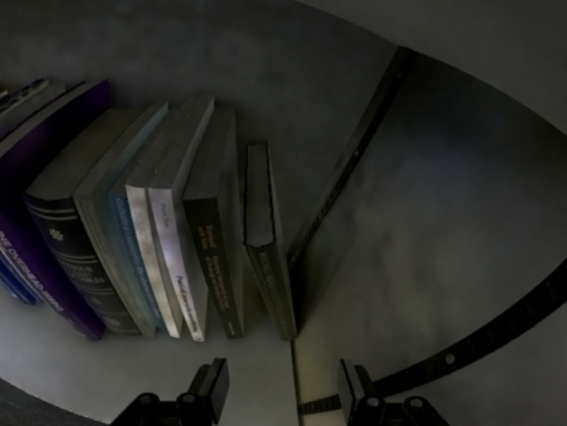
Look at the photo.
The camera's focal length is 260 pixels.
Give the lateral move that would center the gripper on the black book @ x=263, y=213. In cm, please. Positive means right.
Answer: -1.7
Find: distance between gripper tips and the thick black book @ x=108, y=124. In cm, please.
Answer: 24.8
Find the left/right offset of the blue book @ x=20, y=298 relative to the tips of the gripper. In cm, please. Positive means right.
Answer: -34.8
in gripper frame, up/down to the pale grey booklet @ x=116, y=259? In cm, please. Use signs: + is up.
Answer: +5.5
For the TCP to reach the spot at pixel x=191, y=202, what translation is needed in the TCP frame? In cm, please. Positive means right and up and forward.
Answer: [-5.5, +9.8, +1.3]
Which way, up or down in its own camera frame, should the end effector shift to point directly at the black book @ x=263, y=213?
Answer: up
How far apart sideways are the gripper tips and the pale grey booklet @ x=116, y=259, and in what direction? In cm, please. Use signs: + is right.
Answer: -12.9
